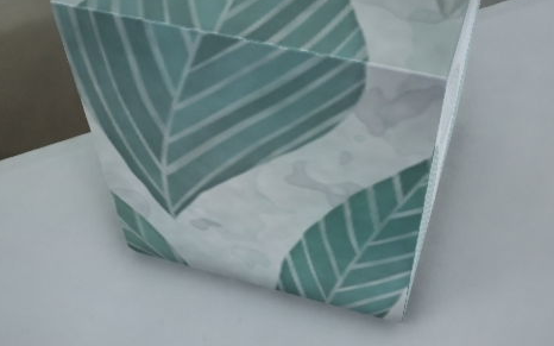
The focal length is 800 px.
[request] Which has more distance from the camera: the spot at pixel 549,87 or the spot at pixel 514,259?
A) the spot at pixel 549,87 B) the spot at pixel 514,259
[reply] A
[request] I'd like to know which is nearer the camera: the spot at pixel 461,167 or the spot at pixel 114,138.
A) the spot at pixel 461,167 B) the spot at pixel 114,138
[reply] B
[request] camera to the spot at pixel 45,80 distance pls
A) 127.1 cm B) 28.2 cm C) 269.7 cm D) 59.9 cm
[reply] D
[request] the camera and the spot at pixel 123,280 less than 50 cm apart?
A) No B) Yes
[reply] B
